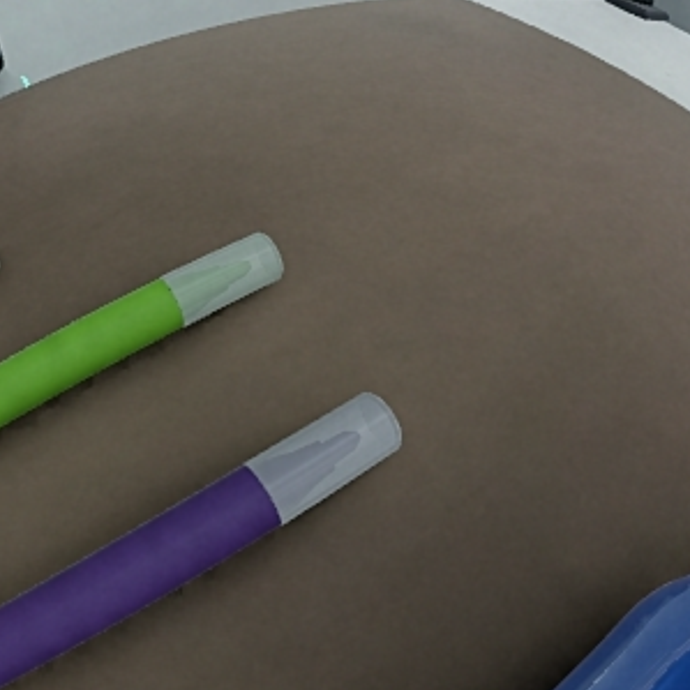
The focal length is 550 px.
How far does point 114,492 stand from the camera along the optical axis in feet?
0.406

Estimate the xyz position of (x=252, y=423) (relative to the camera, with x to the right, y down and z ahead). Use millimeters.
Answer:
(-24, 20, 139)

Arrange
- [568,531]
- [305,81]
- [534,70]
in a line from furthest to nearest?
[534,70], [305,81], [568,531]

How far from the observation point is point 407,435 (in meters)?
0.139

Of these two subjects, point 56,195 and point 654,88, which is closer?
point 56,195

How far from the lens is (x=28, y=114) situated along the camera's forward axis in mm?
265

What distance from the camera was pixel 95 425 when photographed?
0.136m

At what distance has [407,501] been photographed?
0.416ft

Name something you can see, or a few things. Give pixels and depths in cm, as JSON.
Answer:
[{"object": "green pen", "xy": [33, 365], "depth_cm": 12.8}, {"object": "purple pen", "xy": [213, 522], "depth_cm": 10.4}]

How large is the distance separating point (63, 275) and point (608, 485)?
18.5cm

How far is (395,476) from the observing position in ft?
0.430

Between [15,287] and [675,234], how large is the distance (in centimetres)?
26.5

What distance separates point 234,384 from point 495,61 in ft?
0.952

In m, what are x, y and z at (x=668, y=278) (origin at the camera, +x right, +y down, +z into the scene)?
(0.126, -0.029, 0.187)

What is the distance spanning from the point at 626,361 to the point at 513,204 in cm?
8.0

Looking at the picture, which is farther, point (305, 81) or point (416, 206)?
point (305, 81)

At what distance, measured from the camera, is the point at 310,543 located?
11.9cm

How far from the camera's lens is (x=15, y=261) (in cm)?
17.9
